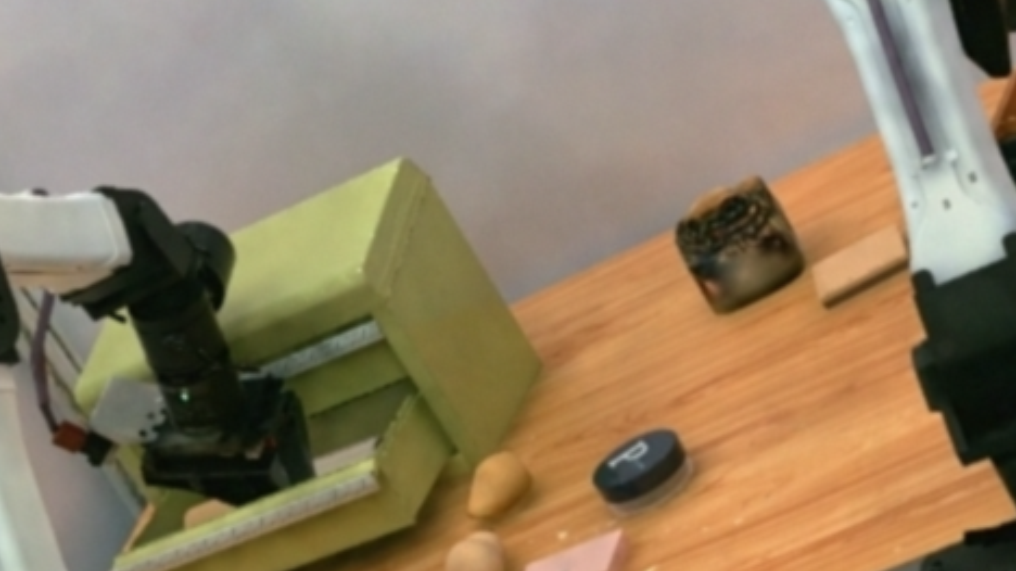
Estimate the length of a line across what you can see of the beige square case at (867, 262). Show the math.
Actual size ≈ 6.9 cm
Endpoints: (816, 289), (905, 243)
Size in pixels = √((905 - 816)² + (289 - 243)²) = 100 px
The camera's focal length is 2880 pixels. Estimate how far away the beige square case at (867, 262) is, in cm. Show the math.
Depth = focal length × actual size / size in pixels = 2880 × 6.9 / 100 = 198.7 cm
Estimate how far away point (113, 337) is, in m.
2.211
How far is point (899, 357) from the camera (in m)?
1.864
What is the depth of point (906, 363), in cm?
185.0
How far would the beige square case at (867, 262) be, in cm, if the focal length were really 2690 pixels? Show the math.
Depth = focal length × actual size / size in pixels = 2690 × 6.9 / 100 = 185.6 cm
